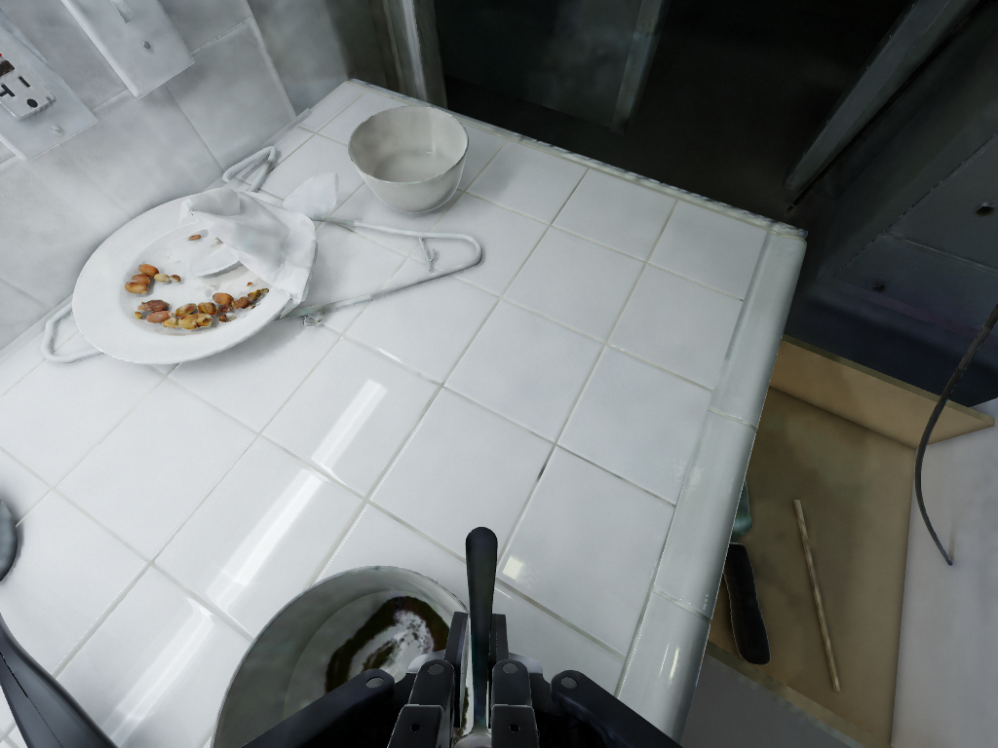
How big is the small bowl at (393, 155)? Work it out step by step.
True size ≈ 12.3 cm
Edges: (347, 143), (462, 170)
Size in the image = √((462 − 347)² + (170 − 143)²) = 118 px
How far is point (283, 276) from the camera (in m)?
0.365
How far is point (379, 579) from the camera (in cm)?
24.8
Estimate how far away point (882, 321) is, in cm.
149.9
